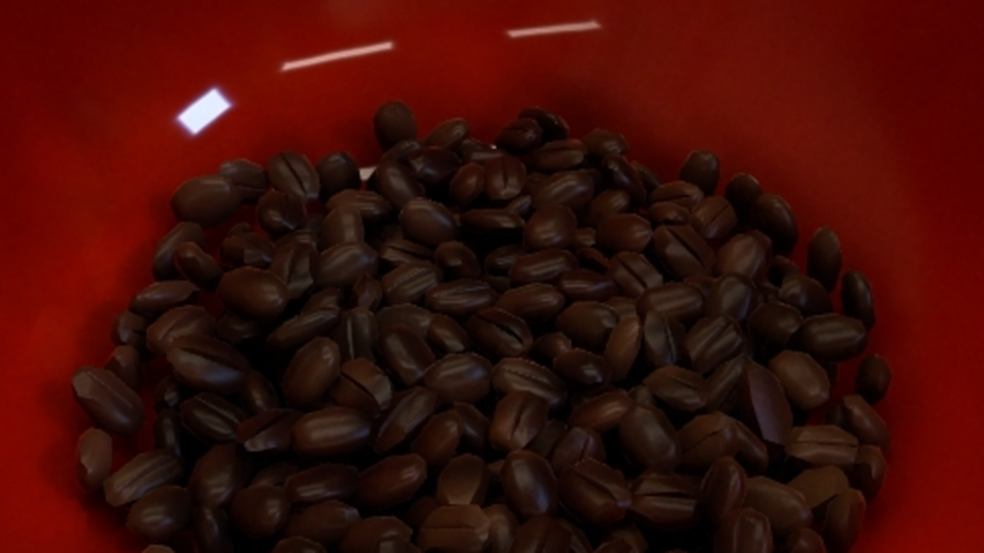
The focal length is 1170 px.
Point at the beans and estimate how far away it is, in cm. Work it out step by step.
Location: (269, 291)
Opposite edges: (166, 449), (319, 239)
Apparent span = √((319 − 166)² + (449 − 239)²) = 260 px
Physical span ≈ 3.6 cm
Depth = focal length × physical span / apparent span = 1170 × 3.6 / 260 = 16.2 cm
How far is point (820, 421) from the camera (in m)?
0.158
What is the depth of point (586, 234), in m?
0.169
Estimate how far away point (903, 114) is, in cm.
16.8
